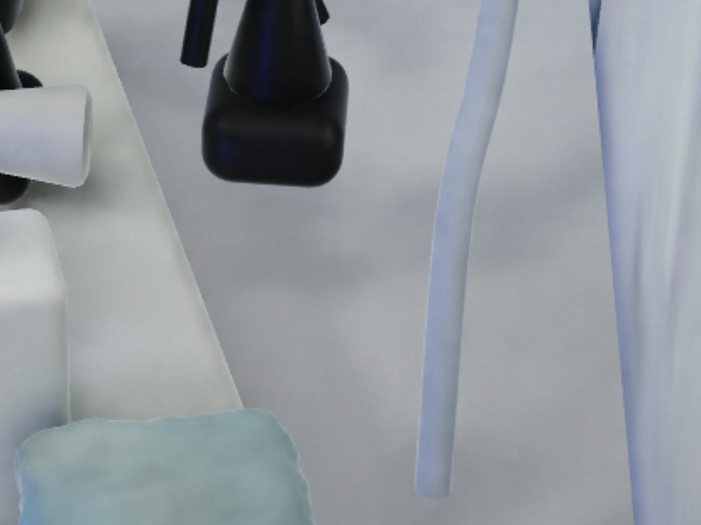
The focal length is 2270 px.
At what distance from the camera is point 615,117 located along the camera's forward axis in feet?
1.56

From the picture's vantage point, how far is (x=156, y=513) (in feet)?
0.98

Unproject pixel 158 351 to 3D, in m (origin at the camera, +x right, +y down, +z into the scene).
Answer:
(-0.031, 0.014, 0.368)

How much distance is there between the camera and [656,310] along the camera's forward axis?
1.262 feet

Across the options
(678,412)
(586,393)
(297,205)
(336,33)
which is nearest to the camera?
(678,412)

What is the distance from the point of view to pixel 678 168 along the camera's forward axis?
1.208 feet

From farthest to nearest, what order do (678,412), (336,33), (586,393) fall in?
(336,33) → (586,393) → (678,412)

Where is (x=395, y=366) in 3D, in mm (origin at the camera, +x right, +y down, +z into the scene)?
(8, 19, 421)

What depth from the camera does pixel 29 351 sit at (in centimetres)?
31.4

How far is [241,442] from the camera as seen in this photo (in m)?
0.31

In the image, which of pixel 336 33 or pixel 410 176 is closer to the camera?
pixel 410 176

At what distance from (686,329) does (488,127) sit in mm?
44

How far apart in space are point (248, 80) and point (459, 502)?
3.29 inches

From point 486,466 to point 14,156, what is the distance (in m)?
0.10

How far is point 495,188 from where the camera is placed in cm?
47.1

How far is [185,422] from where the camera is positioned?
1.043ft

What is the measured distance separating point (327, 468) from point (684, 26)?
98 mm

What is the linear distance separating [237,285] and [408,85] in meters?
0.09

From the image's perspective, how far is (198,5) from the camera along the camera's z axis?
1.291 feet

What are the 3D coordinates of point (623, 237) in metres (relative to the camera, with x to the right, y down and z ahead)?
(0.053, -0.005, 0.444)

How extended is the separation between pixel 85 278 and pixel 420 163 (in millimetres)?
114

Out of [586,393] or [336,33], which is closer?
[586,393]
